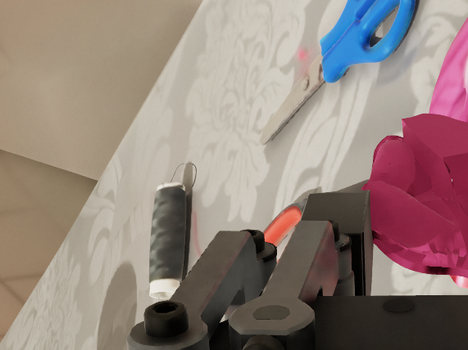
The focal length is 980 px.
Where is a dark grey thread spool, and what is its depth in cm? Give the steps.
Position in the image: (173, 194)
Opposite edges: (150, 228), (185, 233)
Apparent size = sqrt((185 - 150)**2 + (233 - 228)**2) = 35 px
True size ~ 1.9 cm
Depth = focal length * true size / apparent size = 980 * 1.9 / 35 = 53.2 cm
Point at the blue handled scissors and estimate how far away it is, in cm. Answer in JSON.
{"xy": [370, 4], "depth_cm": 39.1}
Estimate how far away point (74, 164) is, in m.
0.774
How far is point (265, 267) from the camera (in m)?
0.165
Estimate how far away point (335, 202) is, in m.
0.197
